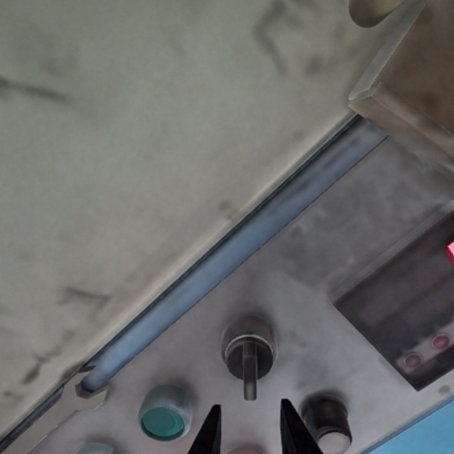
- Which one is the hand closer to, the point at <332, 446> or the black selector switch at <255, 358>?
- The black selector switch at <255, 358>
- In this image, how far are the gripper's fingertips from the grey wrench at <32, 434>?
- About 14.8 cm
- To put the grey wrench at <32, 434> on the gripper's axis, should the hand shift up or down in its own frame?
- Down
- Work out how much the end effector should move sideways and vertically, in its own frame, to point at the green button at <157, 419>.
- Left by 5.1 cm, down by 4.0 cm
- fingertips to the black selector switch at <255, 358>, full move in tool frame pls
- Right by 0.2 cm, up by 1.5 cm, forward by 1.4 cm
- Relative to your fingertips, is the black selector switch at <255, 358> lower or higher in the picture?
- Higher
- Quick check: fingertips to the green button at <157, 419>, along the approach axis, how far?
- About 3.0 cm
